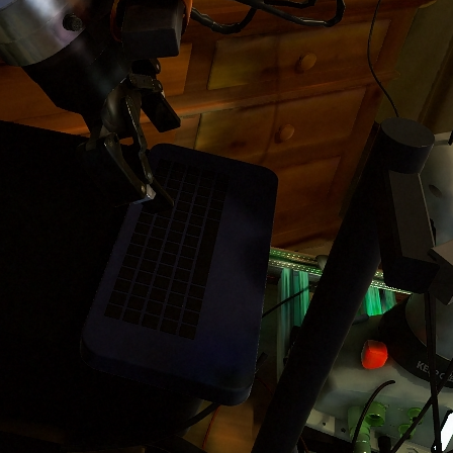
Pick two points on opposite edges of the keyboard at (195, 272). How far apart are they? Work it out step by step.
True size ~ 17.0 cm
Edge pixels: (112, 249), (264, 292)
Size in pixels = sqrt((264 - 112)**2 + (292 - 249)**2) = 158 px
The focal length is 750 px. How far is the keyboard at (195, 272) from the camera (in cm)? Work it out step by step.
Depth = focal length * true size / size in pixels = 750 * 17.0 / 158 = 80.7 cm
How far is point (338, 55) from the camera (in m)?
1.84
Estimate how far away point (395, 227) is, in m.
0.40
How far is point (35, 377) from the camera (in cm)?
81.0
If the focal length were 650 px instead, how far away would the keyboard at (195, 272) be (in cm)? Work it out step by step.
Depth = focal length * true size / size in pixels = 650 * 17.0 / 158 = 69.9 cm
